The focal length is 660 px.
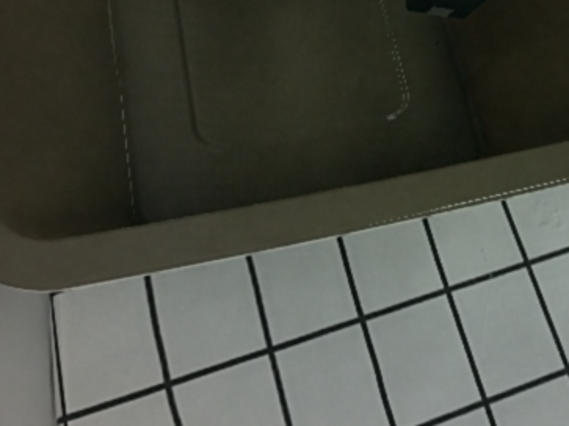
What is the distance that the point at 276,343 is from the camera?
0.934 ft

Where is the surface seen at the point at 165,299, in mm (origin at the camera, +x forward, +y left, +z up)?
(290, 46, -33)

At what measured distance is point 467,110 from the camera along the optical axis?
0.303 m

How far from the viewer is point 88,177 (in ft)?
0.887

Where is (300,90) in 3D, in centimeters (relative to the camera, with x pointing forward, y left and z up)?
(30.8, -0.9, 5.9)

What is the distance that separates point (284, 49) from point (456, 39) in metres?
0.085

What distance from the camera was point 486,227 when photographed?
29.3 centimetres

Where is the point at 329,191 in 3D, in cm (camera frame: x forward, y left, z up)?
(20.7, -1.5, 0.7)

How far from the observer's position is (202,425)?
10.95 inches

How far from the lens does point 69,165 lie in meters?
0.259

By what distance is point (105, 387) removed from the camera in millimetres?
283

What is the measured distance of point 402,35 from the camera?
1.033 feet

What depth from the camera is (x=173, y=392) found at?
0.924 ft
